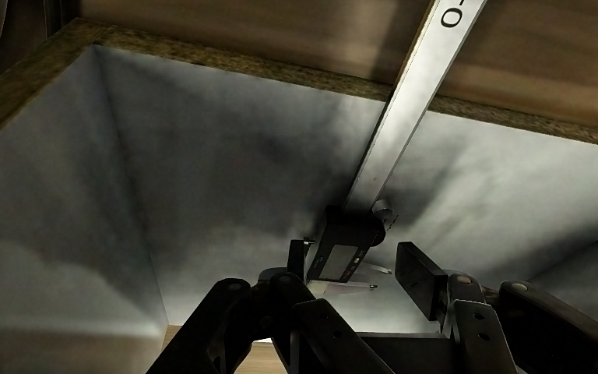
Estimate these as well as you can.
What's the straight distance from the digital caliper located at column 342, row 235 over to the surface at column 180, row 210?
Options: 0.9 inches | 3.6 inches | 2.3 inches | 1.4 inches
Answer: 3.6 inches
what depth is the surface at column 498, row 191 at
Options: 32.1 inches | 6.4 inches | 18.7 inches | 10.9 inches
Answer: 6.4 inches
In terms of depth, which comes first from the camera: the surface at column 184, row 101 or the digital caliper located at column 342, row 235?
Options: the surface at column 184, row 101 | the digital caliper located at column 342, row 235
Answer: the surface at column 184, row 101
